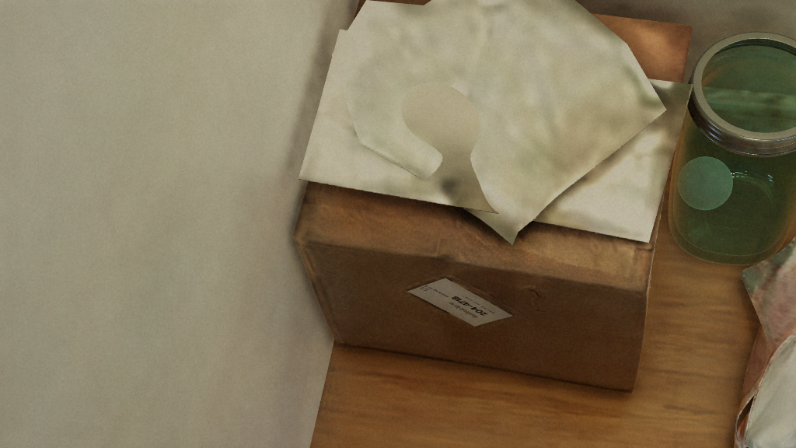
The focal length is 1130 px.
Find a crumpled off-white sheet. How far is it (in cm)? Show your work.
Pixel: (541, 85)
Opposite edges: (363, 4), (602, 161)
Size in the image = sqrt((602 - 363)^2 + (161 - 4)^2) = 286 px
Physical size: about 18.7 cm
Depth = focal length * physical size / size in the image = 1130 * 18.7 / 286 = 73.9 cm
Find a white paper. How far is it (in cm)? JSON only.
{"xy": [429, 106], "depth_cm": 70.8}
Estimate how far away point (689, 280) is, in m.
0.84
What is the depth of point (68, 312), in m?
0.43
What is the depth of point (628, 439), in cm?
78.2
